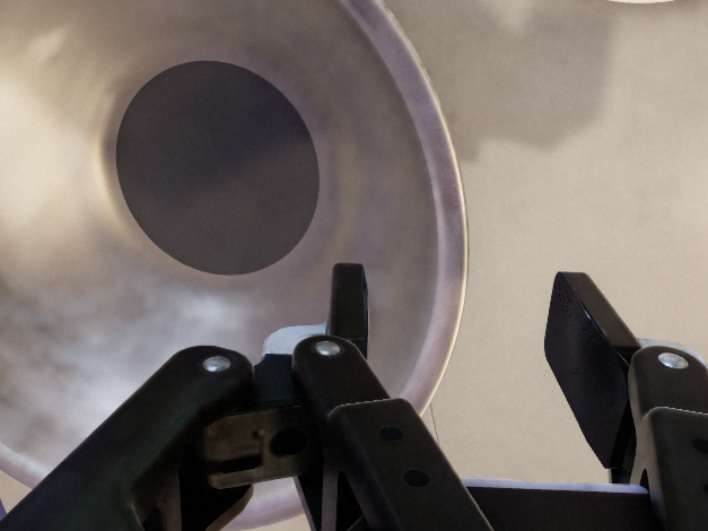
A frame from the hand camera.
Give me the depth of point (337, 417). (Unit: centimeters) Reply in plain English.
Close to 10.0 centimetres.
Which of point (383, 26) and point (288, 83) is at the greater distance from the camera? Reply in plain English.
That would be point (288, 83).
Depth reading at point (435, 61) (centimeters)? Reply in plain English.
23.9 centimetres.
